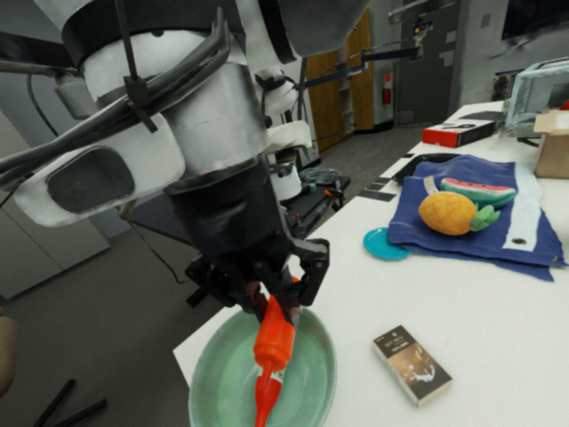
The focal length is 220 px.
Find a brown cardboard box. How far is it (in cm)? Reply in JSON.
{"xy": [558, 150], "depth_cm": 50.0}
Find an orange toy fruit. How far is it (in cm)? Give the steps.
Location: (436, 211)
Opposite edges: (443, 233), (462, 195)
Apparent size = √((462 − 443)² + (233 − 195)²) = 42 px
True size ≈ 7.9 cm
Distance from the camera = focal length × true size / apparent size = 220 × 7.9 / 42 = 41.4 cm
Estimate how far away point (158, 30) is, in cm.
8.9
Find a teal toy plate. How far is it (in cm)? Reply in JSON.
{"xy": [387, 250], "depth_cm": 45.5}
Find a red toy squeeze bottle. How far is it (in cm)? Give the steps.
Location: (275, 344)
Opposite edges: (256, 339), (291, 350)
Apparent size = √((291 − 256)² + (350 − 339)²) = 37 px
True size ≈ 3.3 cm
Distance from the camera = focal length × true size / apparent size = 220 × 3.3 / 37 = 19.6 cm
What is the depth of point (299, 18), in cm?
14.4
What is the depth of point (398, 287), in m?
0.382
